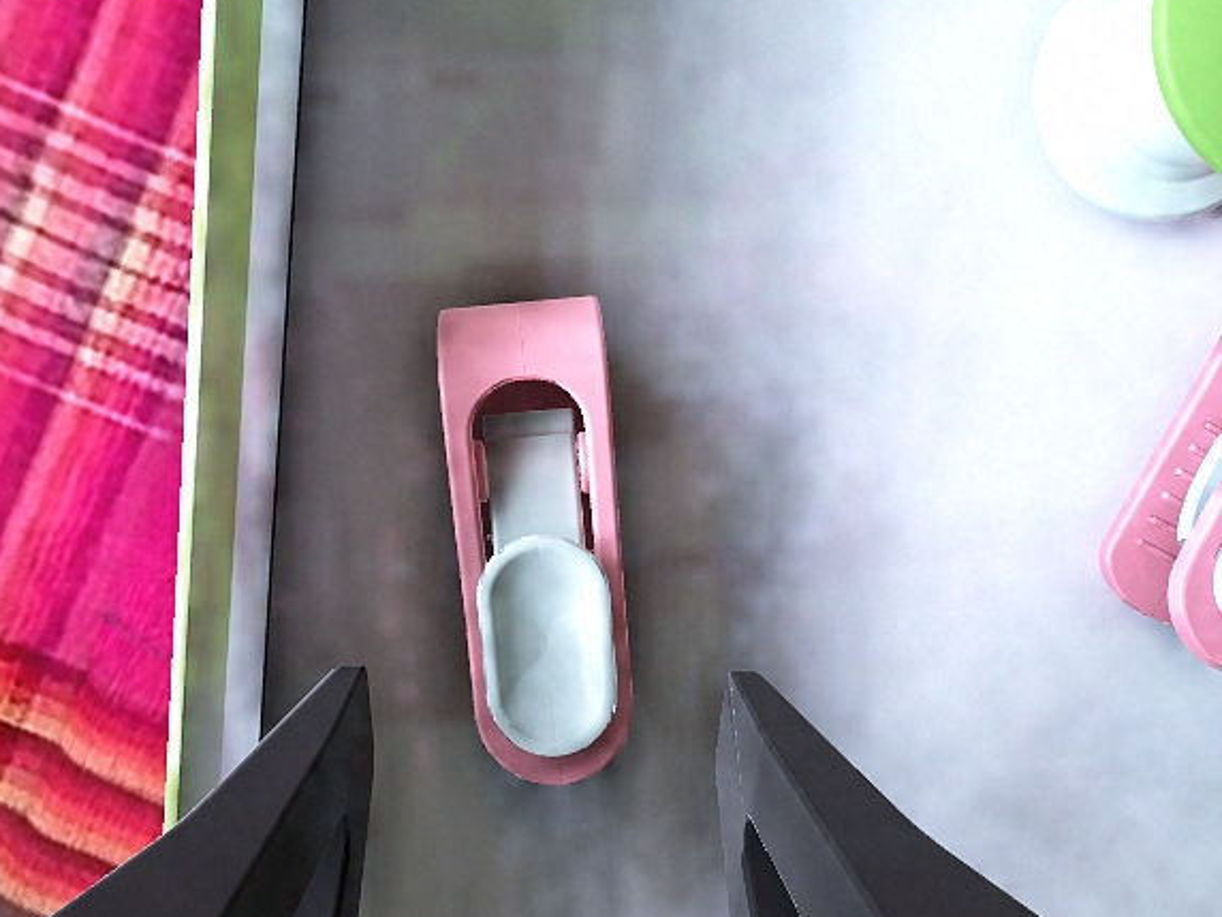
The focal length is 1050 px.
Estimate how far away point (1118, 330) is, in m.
0.128
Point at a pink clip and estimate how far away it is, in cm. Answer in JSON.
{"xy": [552, 454], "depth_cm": 11.5}
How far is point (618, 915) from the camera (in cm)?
13.7
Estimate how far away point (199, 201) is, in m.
0.092
